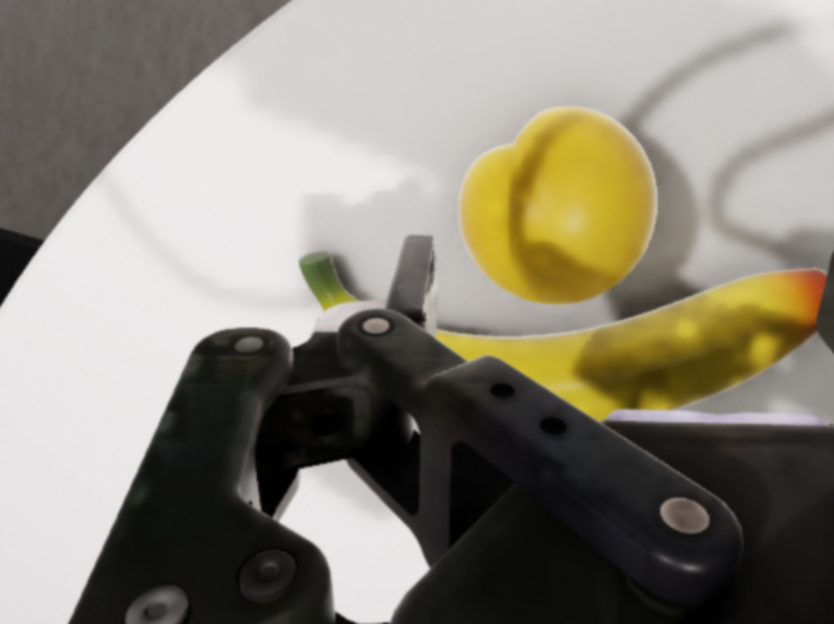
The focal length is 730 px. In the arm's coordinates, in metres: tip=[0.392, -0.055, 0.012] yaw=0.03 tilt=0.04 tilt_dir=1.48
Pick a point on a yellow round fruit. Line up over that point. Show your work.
Yellow round fruit: at (572, 203)
Spot straight below the gripper: (601, 210)
Offset right in the image ≈ -0.008 m
Offset up in the image ≈ 0.002 m
Image right, in the arm's axes = (cos(yaw), sin(yaw)) = (cos(0.03), sin(0.03)) = (1.000, 0.030)
Image up, in the arm's axes = (-sin(yaw), cos(yaw)) = (-0.030, 1.000)
Move = offset right × image right + offset up × image up = -0.008 × (1.000, 0.030) + 0.002 × (-0.030, 1.000) = (-0.008, 0.002) m
Target = tip + move = (0.392, -0.055) + (-0.008, 0.002) = (0.384, -0.053) m
Length of the move = √((-0.008)² + 0.002²) = 0.008 m
Lined up before moving (within 0.02 m)? 0.008 < 0.02, so yes
